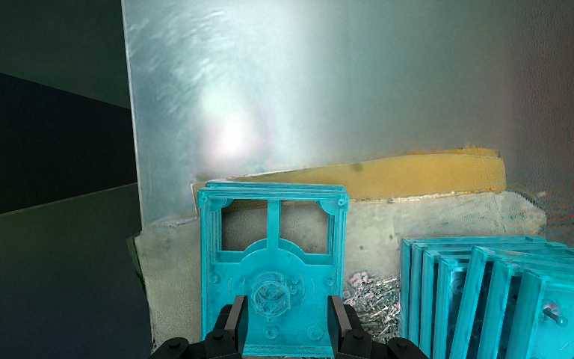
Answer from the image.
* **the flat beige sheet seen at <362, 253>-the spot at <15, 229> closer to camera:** the flat beige sheet seen at <362, 253>
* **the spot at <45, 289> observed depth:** 105cm
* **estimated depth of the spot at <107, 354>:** 107cm
